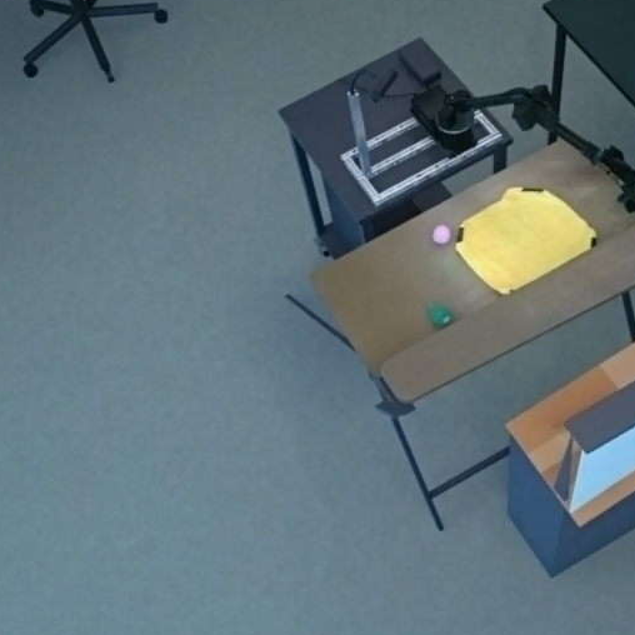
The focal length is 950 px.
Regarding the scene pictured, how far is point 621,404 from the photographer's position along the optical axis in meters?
1.82

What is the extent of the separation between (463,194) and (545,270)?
0.31 m

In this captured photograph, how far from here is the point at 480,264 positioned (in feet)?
7.60

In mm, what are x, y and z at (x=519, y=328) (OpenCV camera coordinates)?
(440, 23, 2067)

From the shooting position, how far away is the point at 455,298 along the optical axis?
7.483 ft

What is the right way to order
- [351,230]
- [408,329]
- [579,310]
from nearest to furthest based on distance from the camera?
1. [579,310]
2. [408,329]
3. [351,230]

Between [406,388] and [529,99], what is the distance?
71.4 cm

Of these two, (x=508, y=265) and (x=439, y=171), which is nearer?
(x=508, y=265)

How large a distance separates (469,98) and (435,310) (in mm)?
534

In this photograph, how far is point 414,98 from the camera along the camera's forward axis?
8.233ft

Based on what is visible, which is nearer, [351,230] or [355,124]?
[355,124]

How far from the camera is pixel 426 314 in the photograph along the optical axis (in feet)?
7.45

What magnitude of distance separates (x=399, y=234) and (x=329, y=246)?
2.431 feet

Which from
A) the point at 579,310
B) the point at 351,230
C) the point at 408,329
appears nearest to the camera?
the point at 579,310

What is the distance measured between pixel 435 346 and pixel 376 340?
0.21 metres

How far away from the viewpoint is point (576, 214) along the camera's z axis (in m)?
2.35

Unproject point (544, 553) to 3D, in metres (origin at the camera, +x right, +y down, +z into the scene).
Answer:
(0.609, 0.632, 2.530)

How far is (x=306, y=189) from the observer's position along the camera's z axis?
2.95 meters

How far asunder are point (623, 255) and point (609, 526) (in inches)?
30.53

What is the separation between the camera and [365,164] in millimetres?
2453

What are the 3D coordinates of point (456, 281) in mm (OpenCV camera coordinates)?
(338, -86, 2304)

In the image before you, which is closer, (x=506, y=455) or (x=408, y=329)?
(x=408, y=329)

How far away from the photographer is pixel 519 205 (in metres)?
2.39
